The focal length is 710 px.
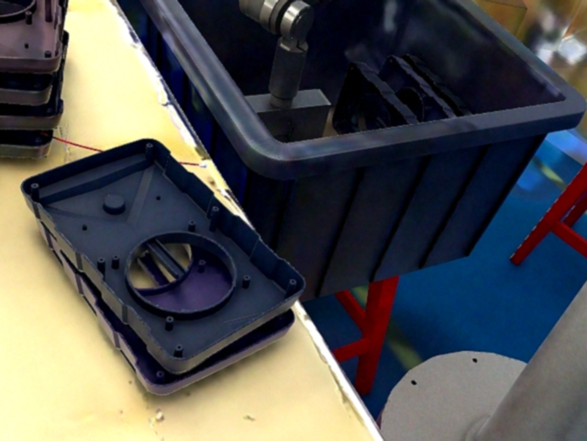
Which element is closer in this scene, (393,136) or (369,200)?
(393,136)

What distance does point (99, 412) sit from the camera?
2.057 ft

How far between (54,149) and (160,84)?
204mm

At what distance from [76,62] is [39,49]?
0.684 ft

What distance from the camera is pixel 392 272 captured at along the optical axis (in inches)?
51.65

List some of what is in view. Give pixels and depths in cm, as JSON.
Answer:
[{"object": "speaker housing", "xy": [116, 227], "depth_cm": 72.7}, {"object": "black housing", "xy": [365, 85], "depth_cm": 140.5}]

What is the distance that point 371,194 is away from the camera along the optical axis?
3.561 ft

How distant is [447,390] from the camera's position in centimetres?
140.5

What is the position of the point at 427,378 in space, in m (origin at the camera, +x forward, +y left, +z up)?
(1.416, -0.268, -0.315)

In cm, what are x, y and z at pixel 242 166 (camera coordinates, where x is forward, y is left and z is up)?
(102.1, 7.3, 7.7)

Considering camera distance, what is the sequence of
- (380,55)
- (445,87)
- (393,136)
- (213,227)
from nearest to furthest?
1. (213,227)
2. (393,136)
3. (445,87)
4. (380,55)

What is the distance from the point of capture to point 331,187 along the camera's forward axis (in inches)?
40.33

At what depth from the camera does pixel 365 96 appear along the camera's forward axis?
1.393m

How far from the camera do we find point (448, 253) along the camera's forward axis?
1.361 meters

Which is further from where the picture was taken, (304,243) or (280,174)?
(304,243)

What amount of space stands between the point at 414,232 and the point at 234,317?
24.57 inches

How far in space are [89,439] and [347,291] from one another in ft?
3.583

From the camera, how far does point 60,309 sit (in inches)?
27.46
